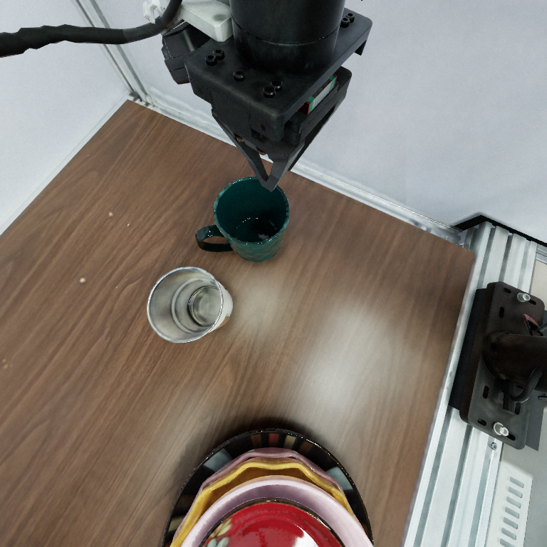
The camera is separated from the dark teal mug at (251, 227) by 28.4 cm.
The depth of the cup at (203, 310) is 24.9 cm.
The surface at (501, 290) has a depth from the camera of 25.2 cm.
